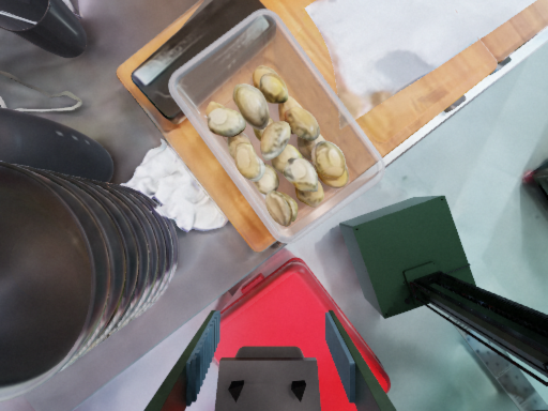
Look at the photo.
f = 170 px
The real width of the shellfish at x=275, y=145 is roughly 1.4 inches.
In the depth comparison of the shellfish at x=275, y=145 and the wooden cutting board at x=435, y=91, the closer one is the shellfish.
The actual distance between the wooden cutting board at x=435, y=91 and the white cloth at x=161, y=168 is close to 18.5 inches.
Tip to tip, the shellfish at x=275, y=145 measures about 2.4 inches.
